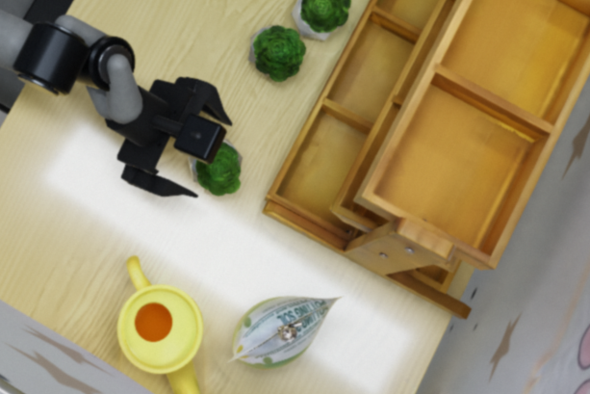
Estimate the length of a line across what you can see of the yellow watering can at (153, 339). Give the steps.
Actual size: about 9.2 cm
Edge pixels: (118, 341), (201, 338)
Size in pixels = sqrt((201 - 118)^2 + (341 - 338)^2) = 83 px
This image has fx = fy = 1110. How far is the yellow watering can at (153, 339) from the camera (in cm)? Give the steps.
Depth = focal length * actual size / size in pixels = 1110 * 9.2 / 83 = 123.0 cm
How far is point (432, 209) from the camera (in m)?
1.024
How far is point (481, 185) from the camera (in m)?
1.030
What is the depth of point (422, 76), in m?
1.007
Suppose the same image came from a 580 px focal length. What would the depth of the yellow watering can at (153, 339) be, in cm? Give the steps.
Depth = focal length * actual size / size in pixels = 580 * 9.2 / 83 = 64.3 cm
